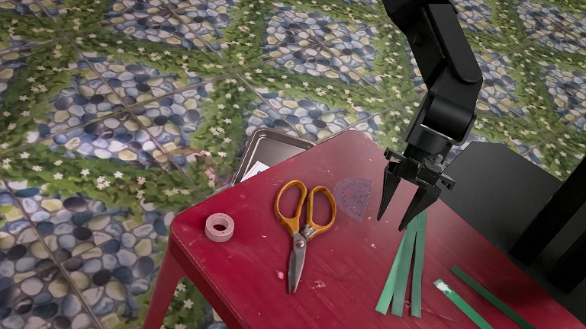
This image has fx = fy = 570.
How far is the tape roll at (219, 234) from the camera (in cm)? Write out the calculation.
Actual span ≈ 4.2 cm
Edges: (205, 227), (234, 227)
Span in pixels = 234 − 205 = 29 px
Distance = focal length × actual span ÷ span in pixels = 570 × 4.2 ÷ 29 = 82.6 cm
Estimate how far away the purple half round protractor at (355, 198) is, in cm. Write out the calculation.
Actual span ≈ 5.8 cm
Edges: (334, 191), (367, 202)
Span in pixels = √((367 − 334)² + (202 − 191)²) = 35 px
Distance = focal length × actual span ÷ span in pixels = 570 × 5.8 ÷ 35 = 94.5 cm
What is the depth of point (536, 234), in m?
1.183
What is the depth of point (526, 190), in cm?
140.9
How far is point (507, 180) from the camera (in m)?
1.423
